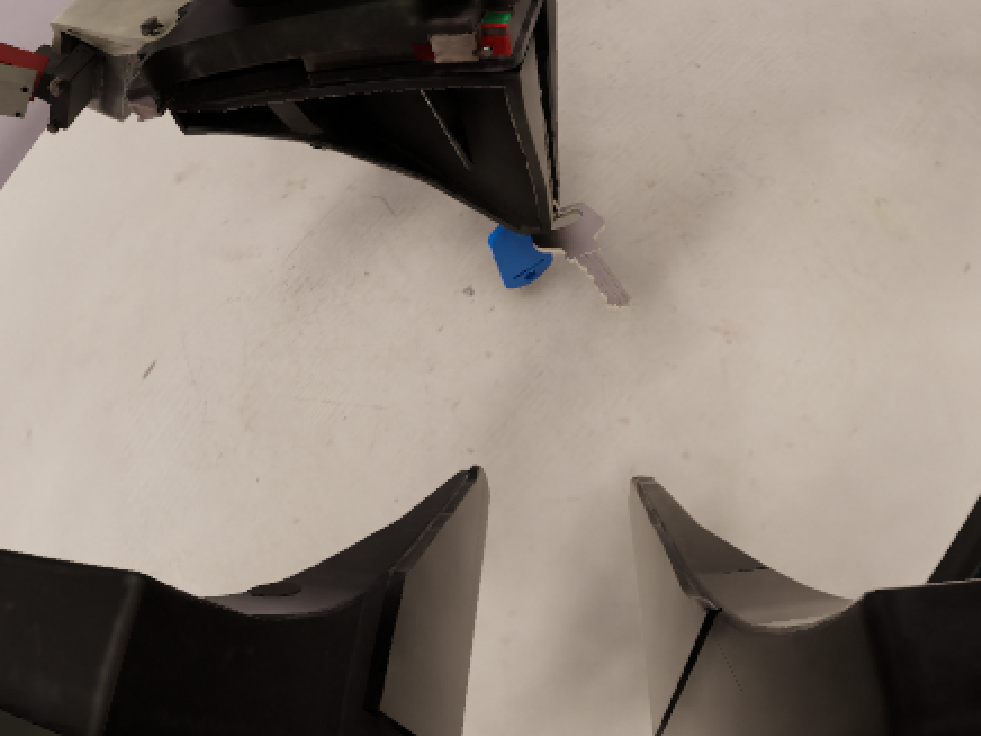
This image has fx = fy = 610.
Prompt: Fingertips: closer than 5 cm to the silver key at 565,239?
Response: No.

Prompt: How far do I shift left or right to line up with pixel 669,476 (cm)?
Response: From here, 4.0 cm right.

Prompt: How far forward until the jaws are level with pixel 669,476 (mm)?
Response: Close to 46 mm.

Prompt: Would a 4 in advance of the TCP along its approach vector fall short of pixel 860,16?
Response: Yes.

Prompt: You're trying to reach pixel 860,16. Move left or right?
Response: My answer: right.

